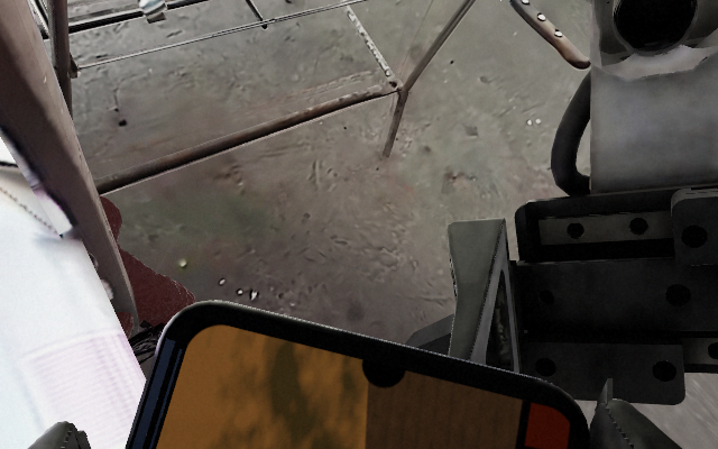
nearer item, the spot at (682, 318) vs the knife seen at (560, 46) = spot at (682, 318)
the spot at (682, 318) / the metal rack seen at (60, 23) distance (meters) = 0.469
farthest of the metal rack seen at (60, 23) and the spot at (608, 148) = metal rack seen at (60, 23)
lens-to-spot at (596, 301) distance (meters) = 0.209
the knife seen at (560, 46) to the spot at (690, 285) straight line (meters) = 0.586
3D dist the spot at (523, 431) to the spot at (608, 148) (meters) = 0.137
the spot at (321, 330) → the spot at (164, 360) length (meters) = 0.026
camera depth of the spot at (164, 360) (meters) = 0.102
